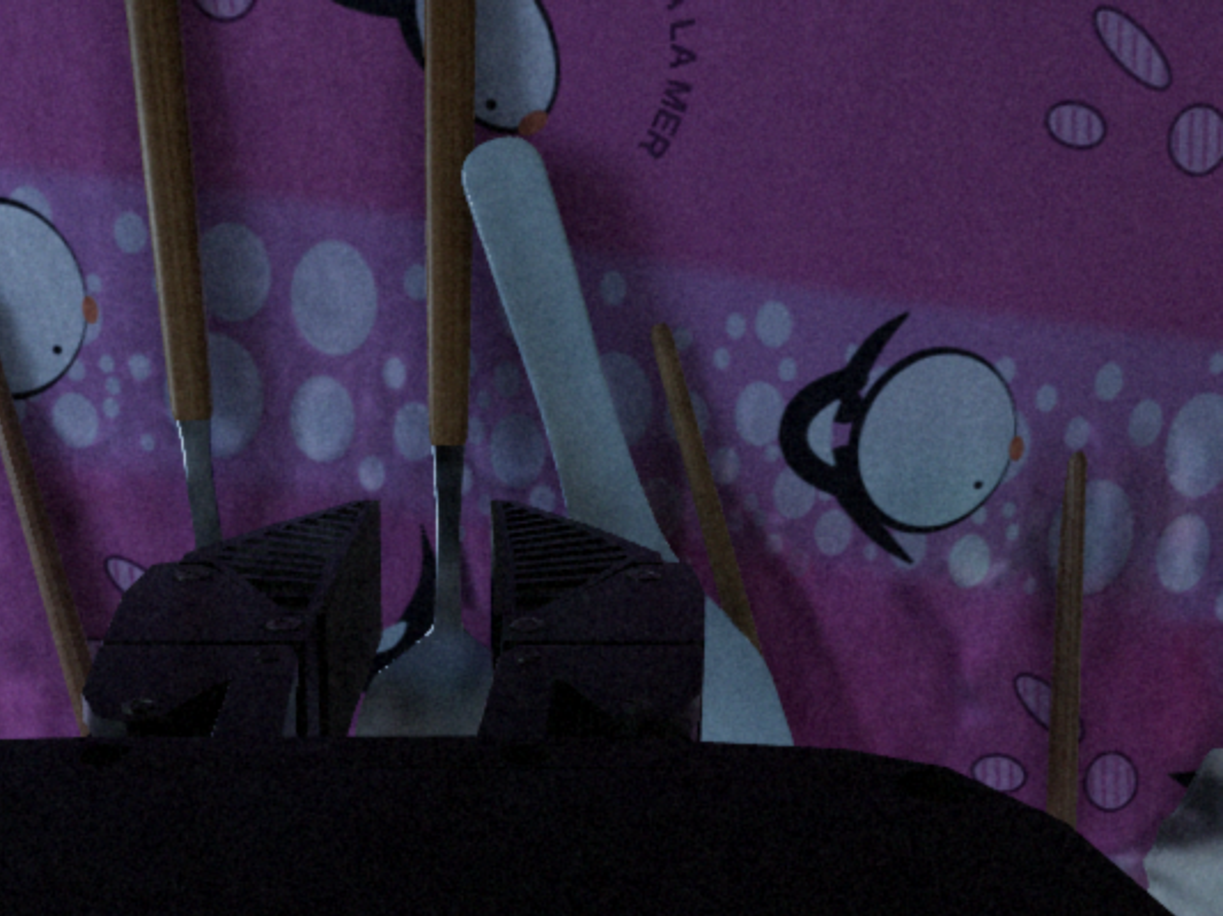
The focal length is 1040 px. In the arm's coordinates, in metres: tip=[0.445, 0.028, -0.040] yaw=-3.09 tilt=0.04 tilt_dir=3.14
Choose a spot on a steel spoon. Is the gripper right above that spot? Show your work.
Steel spoon: at (460, 687)
Spot straight below the gripper: (436, 543)
Gap right in the image ≈ 0.005 m
Gap up in the image ≈ -0.035 m
Image right, in the arm's axes = (cos(yaw), sin(yaw)) = (cos(-3.09), sin(-3.09)) = (-0.999, -0.052)
Image up, in the arm's axes = (-sin(yaw), cos(yaw)) = (0.052, -0.999)
Move = gap right × image right + gap up × image up = 0.005 × (-0.999, -0.052) + (-0.035) × (0.052, -0.999) = (-0.007, 0.035) m
Goal = tip + move = (0.445, 0.028) + (-0.007, 0.035) = (0.438, 0.063) m
Distance to move = √((-0.007)² + 0.035²) = 0.036 m
Lined up (within 0.02 m)? 0.036 ≥ 0.02, so no
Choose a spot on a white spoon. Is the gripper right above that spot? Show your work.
White spoon: at (505, 187)
Spot straight below the gripper: (436, 543)
Gap right in the image ≈ 0.014 m
Gap up in the image ≈ 0.071 m
Image right, in the arm's axes = (cos(yaw), sin(yaw)) = (cos(-3.09), sin(-3.09)) = (-0.999, -0.052)
Image up, in the arm's axes = (-sin(yaw), cos(yaw)) = (0.052, -0.999)
Move = gap right × image right + gap up × image up = 0.014 × (-0.999, -0.052) + 0.071 × (0.052, -0.999) = (-0.010, -0.072) m
Goal = tip + move = (0.445, 0.028) + (-0.010, -0.072) = (0.435, -0.044) m
Distance to move = √((-0.010)² + (-0.072)²) = 0.073 m
Lined up (within 0.02 m)? 0.073 ≥ 0.02, so no
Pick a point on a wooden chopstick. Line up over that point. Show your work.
Wooden chopstick: at (14, 464)
Spot straight below the gripper: (436, 543)
Gap right in the image ≈ -0.087 m
Gap up in the image ≈ 0.016 m
Image right, in the arm's axes = (cos(yaw), sin(yaw)) = (cos(-3.09), sin(-3.09)) = (-0.999, -0.052)
Image up, in the arm's axes = (-sin(yaw), cos(yaw)) = (0.052, -0.999)
Move = gap right × image right + gap up × image up = -0.087 × (-0.999, -0.052) + 0.016 × (0.052, -0.999) = (0.088, -0.011) m
Goal = tip + move = (0.445, 0.028) + (0.088, -0.011) = (0.533, 0.017) m
Distance to move = √(0.088² + (-0.011)²) = 0.089 m
Lined up before moving (within 0.02 m)? 0.089 ≥ 0.02, so no
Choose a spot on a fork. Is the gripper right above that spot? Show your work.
Fork: at (164, 86)
Spot straight below the gripper: (436, 543)
Gap right in the image ≈ -0.052 m
Gap up in the image ≈ 0.091 m
Image right, in the arm's axes = (cos(yaw), sin(yaw)) = (cos(-3.09), sin(-3.09)) = (-0.999, -0.052)
Image up, in the arm's axes = (-sin(yaw), cos(yaw)) = (0.052, -0.999)
Move = gap right × image right + gap up × image up = -0.052 × (-0.999, -0.052) + 0.091 × (0.052, -0.999) = (0.057, -0.088) m
Goal = tip + move = (0.445, 0.028) + (0.057, -0.088) = (0.502, -0.060) m
Distance to move = √(0.057² + (-0.088)²) = 0.105 m
Lined up (within 0.02 m)? 0.105 ≥ 0.02, so no
